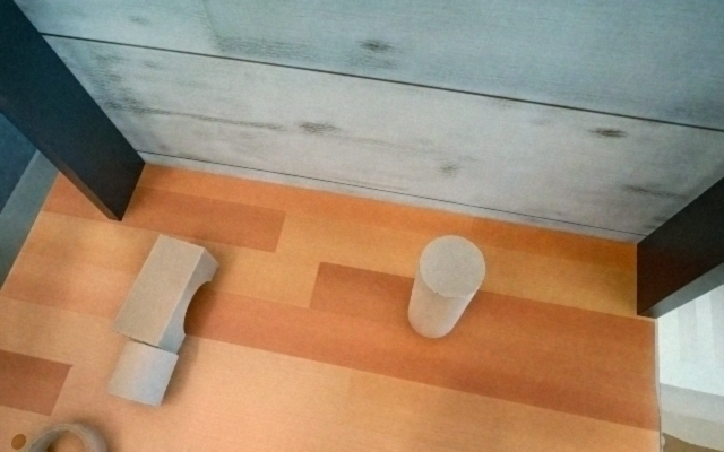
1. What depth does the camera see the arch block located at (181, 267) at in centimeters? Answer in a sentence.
The arch block located at (181, 267) sits about 28.7 centimeters away.
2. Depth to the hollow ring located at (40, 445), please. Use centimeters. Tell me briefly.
About 27.1 centimeters from the camera.
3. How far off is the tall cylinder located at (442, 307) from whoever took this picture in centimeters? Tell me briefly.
Around 23.0 centimeters.
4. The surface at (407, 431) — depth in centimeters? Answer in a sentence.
That's 27.7 centimeters.
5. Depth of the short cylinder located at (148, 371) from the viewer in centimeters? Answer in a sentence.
I'd estimate 26.7 centimeters.
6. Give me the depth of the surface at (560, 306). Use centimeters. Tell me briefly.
30.1 centimeters from the camera.
